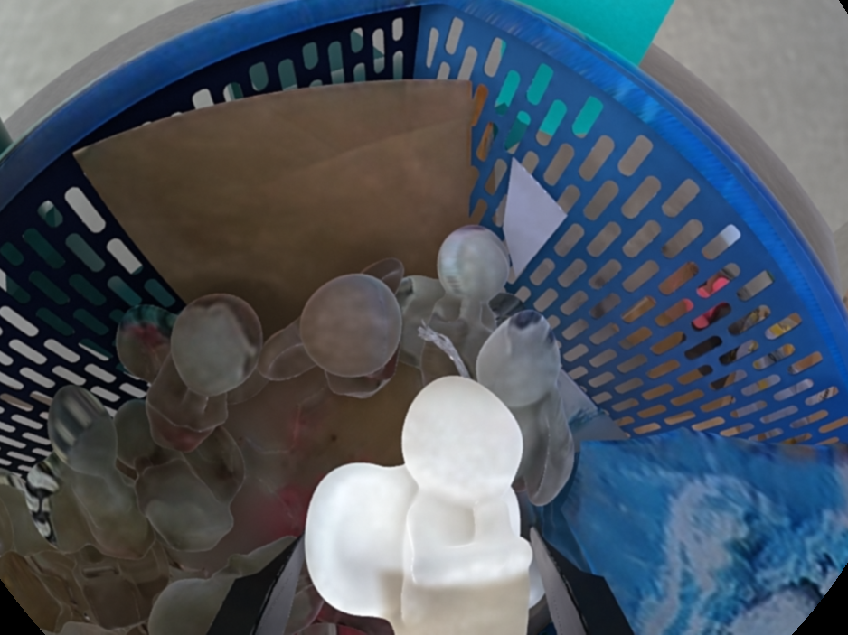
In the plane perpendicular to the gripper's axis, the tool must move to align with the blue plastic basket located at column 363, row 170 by three centimetres to the left and fourteen centimetres up.
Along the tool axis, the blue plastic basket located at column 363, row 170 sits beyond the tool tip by seven centimetres.
